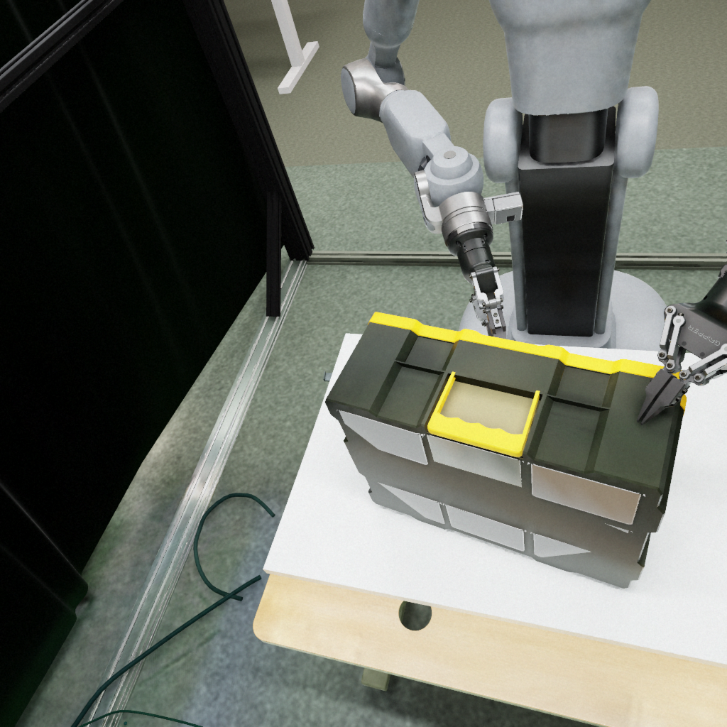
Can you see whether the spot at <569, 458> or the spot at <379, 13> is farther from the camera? spot at <379, 13>
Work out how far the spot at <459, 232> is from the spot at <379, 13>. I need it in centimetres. 39.6
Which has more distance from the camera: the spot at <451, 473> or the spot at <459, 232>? spot at <459, 232>
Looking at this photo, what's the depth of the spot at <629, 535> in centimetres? 68.1
